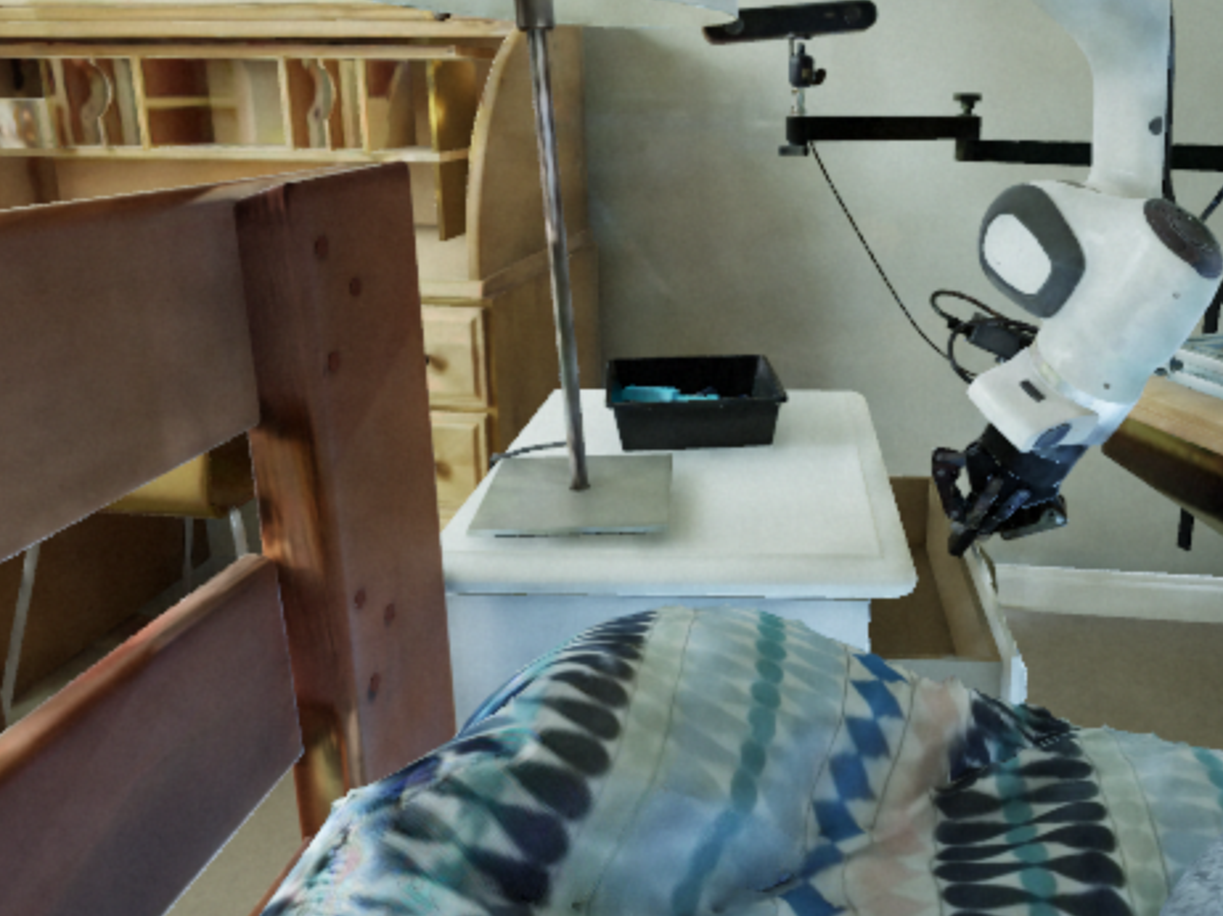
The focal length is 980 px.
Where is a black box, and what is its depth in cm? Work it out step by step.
Position in the image: (724, 419)
Opposite edges: (604, 405), (788, 399)
Apparent size = √((788 − 604)² + (405 − 399)²) = 184 px
True size ≈ 16.9 cm
Depth = focal length × true size / apparent size = 980 × 16.9 / 184 = 90.0 cm
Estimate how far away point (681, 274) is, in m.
1.927
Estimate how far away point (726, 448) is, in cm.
92.1
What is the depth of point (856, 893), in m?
0.478
